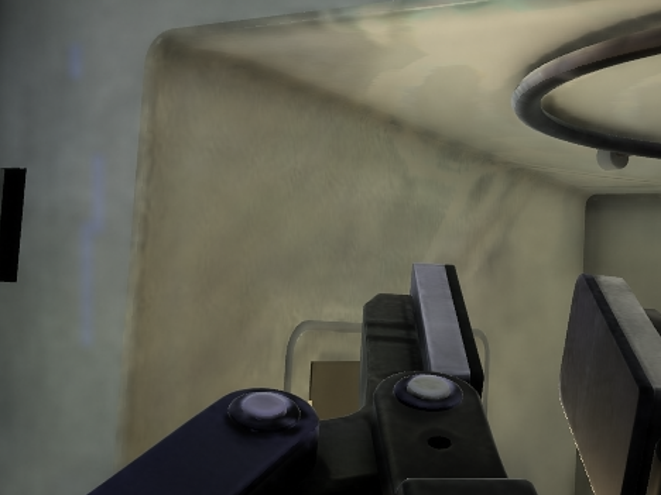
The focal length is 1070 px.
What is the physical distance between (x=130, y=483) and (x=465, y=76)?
0.165m

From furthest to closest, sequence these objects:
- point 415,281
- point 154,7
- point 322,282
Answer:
point 322,282 → point 154,7 → point 415,281

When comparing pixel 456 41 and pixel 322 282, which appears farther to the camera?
pixel 322 282

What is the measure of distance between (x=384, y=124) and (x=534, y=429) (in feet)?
0.514

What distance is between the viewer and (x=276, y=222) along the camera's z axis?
0.259 meters

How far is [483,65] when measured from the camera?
235 mm

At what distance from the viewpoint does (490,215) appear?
1.206 ft

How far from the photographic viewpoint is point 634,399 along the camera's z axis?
13.1 centimetres

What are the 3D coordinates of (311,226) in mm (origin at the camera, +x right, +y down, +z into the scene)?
(-5, -5, 273)

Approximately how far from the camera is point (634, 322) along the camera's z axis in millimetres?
146

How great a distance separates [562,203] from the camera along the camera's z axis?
427mm

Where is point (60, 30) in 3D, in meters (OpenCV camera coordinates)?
(-0.060, -0.049, 0.235)

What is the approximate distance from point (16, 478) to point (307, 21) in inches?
4.57

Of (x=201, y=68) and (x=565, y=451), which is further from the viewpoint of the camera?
(x=565, y=451)

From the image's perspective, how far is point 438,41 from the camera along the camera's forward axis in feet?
0.712

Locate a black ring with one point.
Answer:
(547, 78)

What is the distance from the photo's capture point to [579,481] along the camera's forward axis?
0.443m

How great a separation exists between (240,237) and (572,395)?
4.17 inches
